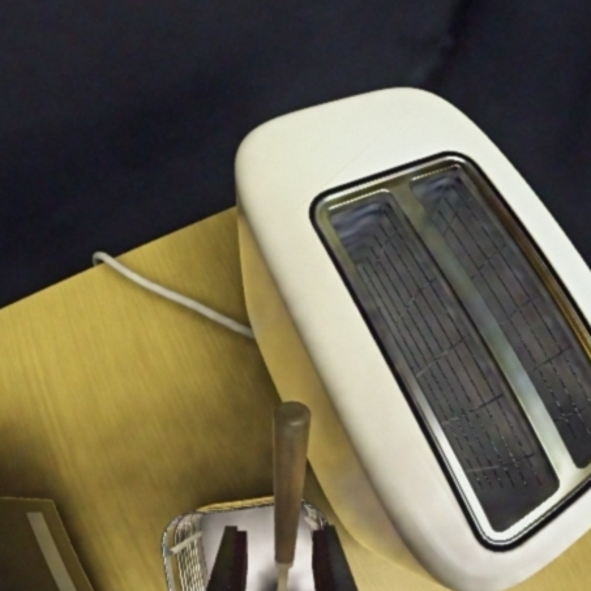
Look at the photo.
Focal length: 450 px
Question: from the fingertips, is the wooden handled utensil located at <298, 422> under 4 in away
Answer: yes

Question: From the fingertips, how would one move along the gripper's axes to arrive at the white bread toaster located at <439, 475> (inches)? A rough figure will do. Reply in plain English.
Answer: Expressed in the hand's own frame, the displacement to the white bread toaster located at <439, 475> is 2 in to the right, 1 in up and 0 in forward.

Question: From the jaws, how far left or right is the spot at <137, 553> (inches)? A rough figure will do. Reply in plain English.
Answer: For the fingers to line up with the spot at <137, 553>, the hand should shift 4 in to the left.

Question: Gripper needs to face the spot at <285, 223>. What's the shift across and up/down (inches)? A rough figure will do. Reply in plain English.
Answer: The sideways and vertical offset from the gripper's axis to the spot at <285, 223> is 0 in to the right and 4 in up.

Question: Estimate how much forward motion is left before the fingertips draw level with the spot at <285, 223>. (Unit: inches) A rough figure will do. Reply in plain English.
Answer: Measured along the approach axis, the fingertips are short of the spot at <285, 223> by 2 in.

Question: In the tool frame, what's the up/down move from the current aim to the spot at <137, 553> (inches)? A rough figure will do. Reply in plain English.
Answer: In the wrist view, the vertical jog that puts the tool tip in line with the spot at <137, 553> is 4 in down.

